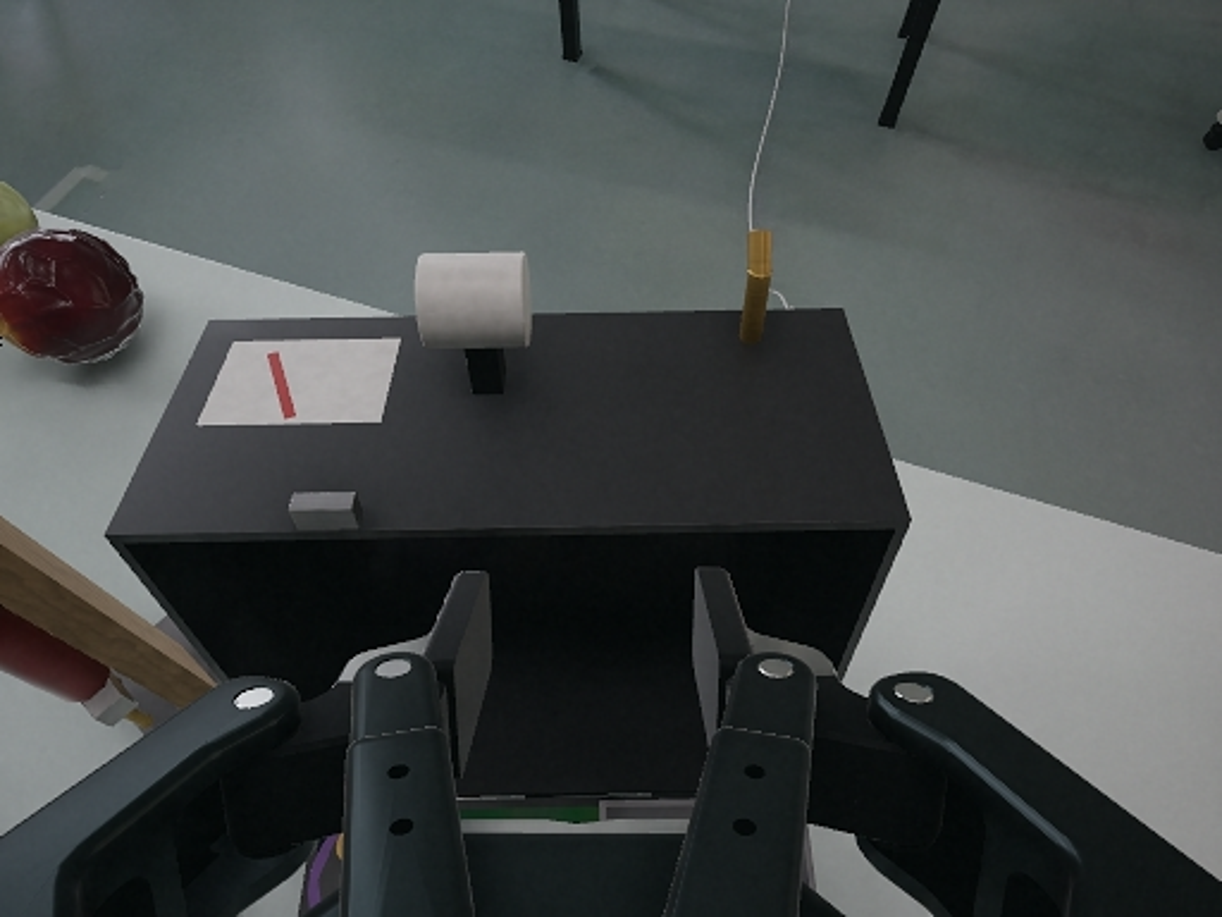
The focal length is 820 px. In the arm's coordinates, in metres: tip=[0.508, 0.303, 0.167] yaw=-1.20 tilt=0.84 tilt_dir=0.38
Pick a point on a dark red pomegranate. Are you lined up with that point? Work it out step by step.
Dark red pomegranate: pixel (99, 299)
Going straight down, the gripper lands at: (605, 769)
Error right in the image ≈ -0.270 m
Error up in the image ≈ 0.239 m
Image right, in the arm's axes = (cos(yaw), sin(yaw)) = (cos(-1.20), sin(-1.20)) = (0.362, -0.932)
Image up, in the arm's axes = (-sin(yaw), cos(yaw)) = (0.932, 0.362)
Move = error right × image right + error up × image up = -0.270 × (0.362, -0.932) + 0.239 × (0.932, 0.362) = (0.125, 0.338) m
Target = tip + move = (0.508, 0.303) + (0.125, 0.338) = (0.633, 0.641) m
Distance to move = √(0.125² + 0.338²) = 0.360 m
Lined up (within 0.02 m)? 0.360 ≥ 0.02, so no
